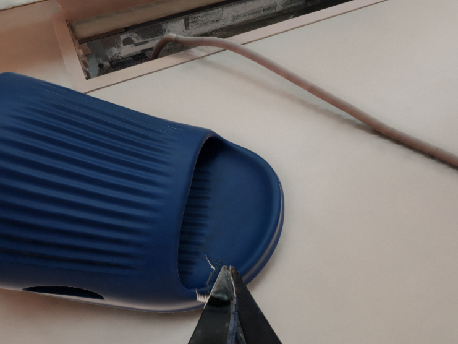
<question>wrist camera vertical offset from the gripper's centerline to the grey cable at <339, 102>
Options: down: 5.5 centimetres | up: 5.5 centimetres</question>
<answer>up: 5.5 centimetres</answer>
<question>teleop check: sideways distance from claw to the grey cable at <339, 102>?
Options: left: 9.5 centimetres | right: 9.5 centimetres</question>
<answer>right: 9.5 centimetres</answer>
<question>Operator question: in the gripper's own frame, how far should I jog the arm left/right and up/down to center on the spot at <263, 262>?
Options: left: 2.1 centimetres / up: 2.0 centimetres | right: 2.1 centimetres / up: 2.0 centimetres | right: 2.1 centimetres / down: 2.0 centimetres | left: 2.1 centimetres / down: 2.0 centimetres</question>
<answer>right: 2.1 centimetres / down: 2.0 centimetres</answer>
